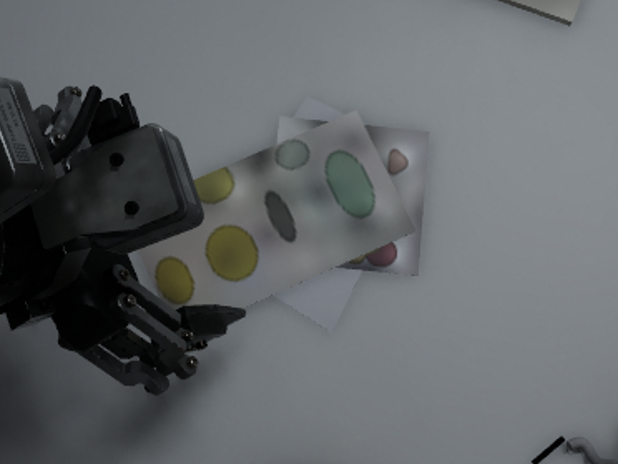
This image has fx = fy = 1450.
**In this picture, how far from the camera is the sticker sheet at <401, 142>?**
757mm

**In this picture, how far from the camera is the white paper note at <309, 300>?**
735mm

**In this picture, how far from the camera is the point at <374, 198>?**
745mm

